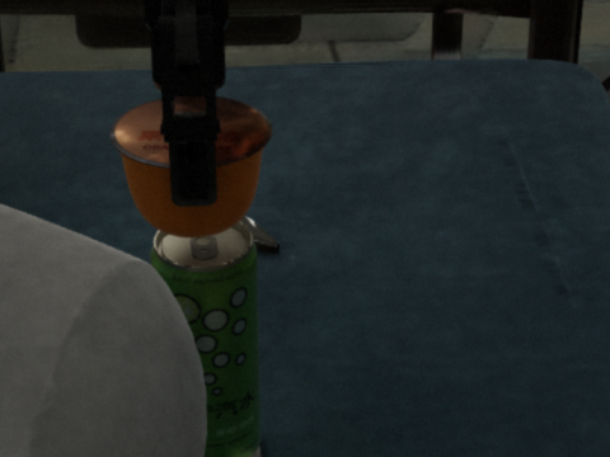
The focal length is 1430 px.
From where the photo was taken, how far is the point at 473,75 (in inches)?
51.32

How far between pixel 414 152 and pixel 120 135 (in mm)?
498

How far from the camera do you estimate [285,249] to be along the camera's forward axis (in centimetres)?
105.6

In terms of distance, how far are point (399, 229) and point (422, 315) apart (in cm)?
11.2

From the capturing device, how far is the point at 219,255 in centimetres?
75.8

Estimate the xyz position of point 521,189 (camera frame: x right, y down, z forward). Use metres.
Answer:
(0.172, -0.031, 1.132)

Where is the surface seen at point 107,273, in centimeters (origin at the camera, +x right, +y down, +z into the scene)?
(-4.5, 1.0, 32.9)

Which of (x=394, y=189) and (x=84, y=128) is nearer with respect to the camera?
(x=394, y=189)

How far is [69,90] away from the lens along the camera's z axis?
4.163 ft

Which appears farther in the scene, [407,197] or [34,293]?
[407,197]

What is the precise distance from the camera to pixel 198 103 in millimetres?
750

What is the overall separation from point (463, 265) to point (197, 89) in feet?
1.454

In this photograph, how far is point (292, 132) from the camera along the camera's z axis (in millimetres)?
1208

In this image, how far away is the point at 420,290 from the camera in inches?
39.89

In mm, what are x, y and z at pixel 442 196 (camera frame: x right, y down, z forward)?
(109, -26, 1123)

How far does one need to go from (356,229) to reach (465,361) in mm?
176

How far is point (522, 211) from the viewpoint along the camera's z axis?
43.48 inches

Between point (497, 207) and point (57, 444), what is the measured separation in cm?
83.1

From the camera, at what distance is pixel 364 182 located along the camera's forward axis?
1.140m

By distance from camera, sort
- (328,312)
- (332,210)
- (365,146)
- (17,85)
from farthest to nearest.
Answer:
1. (17,85)
2. (365,146)
3. (332,210)
4. (328,312)

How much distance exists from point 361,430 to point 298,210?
0.862 ft

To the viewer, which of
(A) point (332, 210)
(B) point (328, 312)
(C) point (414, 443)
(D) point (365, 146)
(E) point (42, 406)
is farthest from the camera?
(D) point (365, 146)
